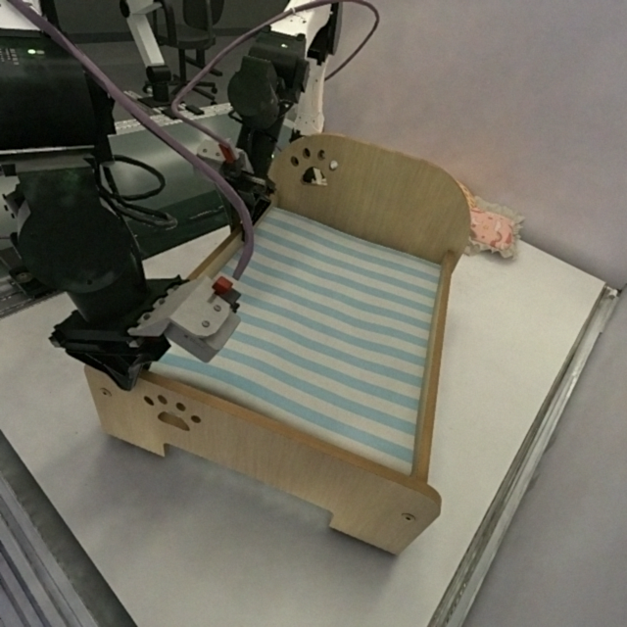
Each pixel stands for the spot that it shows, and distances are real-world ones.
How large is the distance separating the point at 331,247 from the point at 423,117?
0.633 metres

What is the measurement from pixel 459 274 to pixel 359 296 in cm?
36.8

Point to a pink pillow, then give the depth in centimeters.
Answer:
(495, 217), 101.5 centimeters

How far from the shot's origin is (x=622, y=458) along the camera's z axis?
37.8 cm

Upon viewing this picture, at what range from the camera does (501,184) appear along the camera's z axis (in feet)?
3.481

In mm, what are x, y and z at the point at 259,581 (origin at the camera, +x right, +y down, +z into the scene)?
(-59, 289, 439)

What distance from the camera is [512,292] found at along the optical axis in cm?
89.7

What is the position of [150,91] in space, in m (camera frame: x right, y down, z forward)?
(-0.574, -0.781, 1.433)

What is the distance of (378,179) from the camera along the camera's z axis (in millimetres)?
701

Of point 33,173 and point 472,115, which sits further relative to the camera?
point 472,115

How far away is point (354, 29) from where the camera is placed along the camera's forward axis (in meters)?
1.135

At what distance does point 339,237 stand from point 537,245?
63.1 centimetres

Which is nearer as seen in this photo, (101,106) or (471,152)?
(101,106)

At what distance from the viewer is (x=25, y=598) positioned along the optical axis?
438 millimetres

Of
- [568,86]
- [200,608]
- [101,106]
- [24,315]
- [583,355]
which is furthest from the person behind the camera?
[568,86]

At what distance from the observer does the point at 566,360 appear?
2.521 feet

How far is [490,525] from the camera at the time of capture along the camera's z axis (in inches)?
20.94

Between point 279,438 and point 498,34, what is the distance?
1.024 meters
